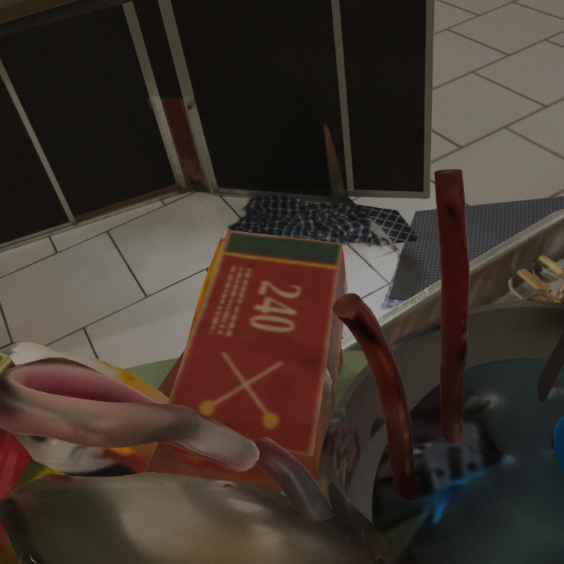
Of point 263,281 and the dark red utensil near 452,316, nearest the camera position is the dark red utensil near 452,316.
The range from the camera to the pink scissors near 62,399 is 10 cm.
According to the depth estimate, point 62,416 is 10 cm from the camera.
